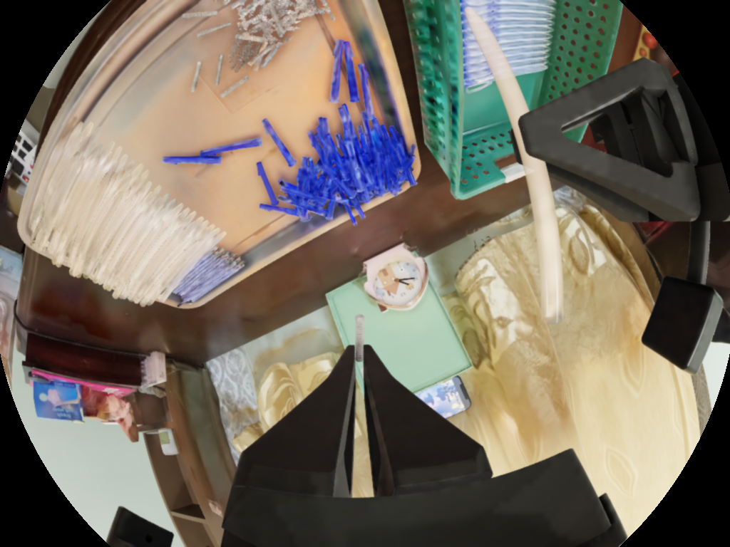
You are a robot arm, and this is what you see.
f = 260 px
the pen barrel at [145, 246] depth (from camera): 7.5 in
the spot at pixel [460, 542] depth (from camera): 0.9 in
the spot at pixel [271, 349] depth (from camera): 24.9 in
